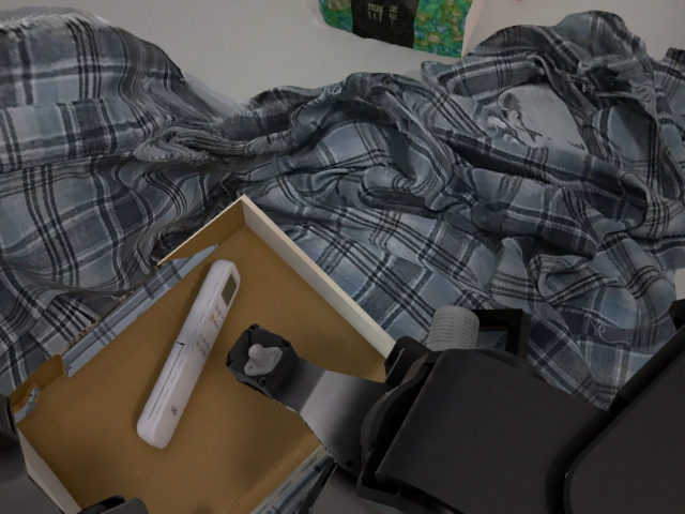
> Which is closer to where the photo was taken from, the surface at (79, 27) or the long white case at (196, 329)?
surface at (79, 27)
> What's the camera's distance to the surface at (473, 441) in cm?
28.1
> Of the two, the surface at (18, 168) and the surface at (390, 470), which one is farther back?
surface at (18, 168)
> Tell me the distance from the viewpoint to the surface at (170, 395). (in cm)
53.6
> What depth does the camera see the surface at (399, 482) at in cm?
28.7
